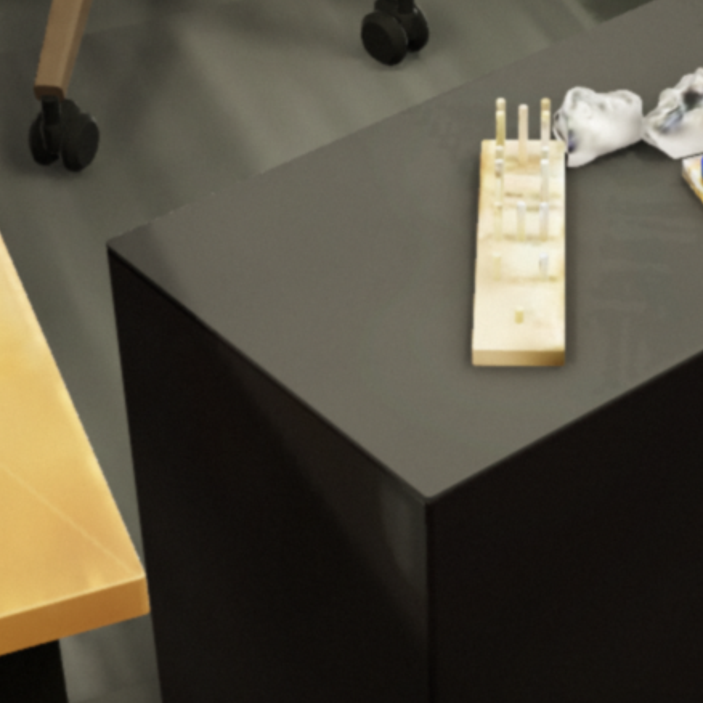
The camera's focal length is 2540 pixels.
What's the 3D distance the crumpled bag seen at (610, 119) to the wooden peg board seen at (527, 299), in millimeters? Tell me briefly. ~178 millimetres
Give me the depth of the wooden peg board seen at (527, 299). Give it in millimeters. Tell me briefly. Around 1510 millimetres.
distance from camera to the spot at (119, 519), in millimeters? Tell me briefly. Close to 1031 millimetres.
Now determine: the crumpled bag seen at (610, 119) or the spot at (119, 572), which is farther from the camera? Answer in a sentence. The crumpled bag seen at (610, 119) is more distant.
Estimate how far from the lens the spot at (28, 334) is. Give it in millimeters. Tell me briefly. Depth: 1127 millimetres.
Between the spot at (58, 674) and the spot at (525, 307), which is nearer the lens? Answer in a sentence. That would be the spot at (58, 674).
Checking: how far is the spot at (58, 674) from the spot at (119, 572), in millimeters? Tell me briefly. ~94 millimetres
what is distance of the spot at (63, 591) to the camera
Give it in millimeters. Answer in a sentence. It's 999 millimetres away.
